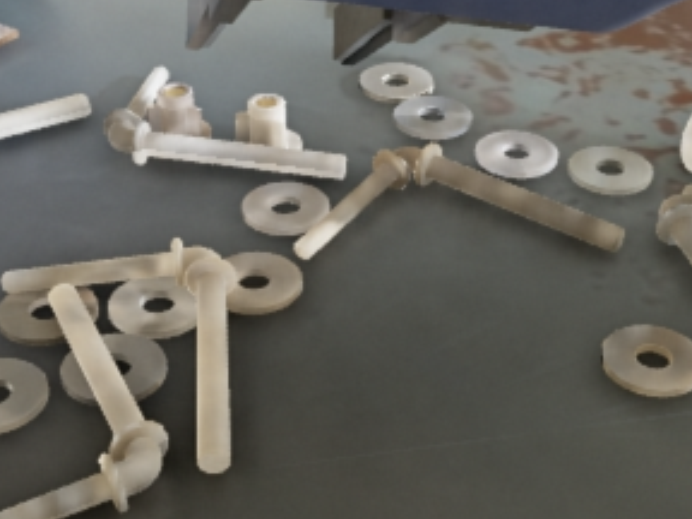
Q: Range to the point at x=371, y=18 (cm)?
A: The depth is 37.2 cm.
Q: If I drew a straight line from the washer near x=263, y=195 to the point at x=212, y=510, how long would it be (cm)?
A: ~13.7 cm
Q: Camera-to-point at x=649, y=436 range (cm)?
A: Approximately 32.8 cm.
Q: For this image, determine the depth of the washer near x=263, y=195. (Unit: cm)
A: I'd estimate 41.6 cm.
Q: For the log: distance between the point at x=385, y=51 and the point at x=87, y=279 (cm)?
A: Just about 19.1 cm.
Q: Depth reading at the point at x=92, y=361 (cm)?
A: Maybe 33.3 cm.
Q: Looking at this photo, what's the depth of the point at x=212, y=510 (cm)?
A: 30.6 cm or so.
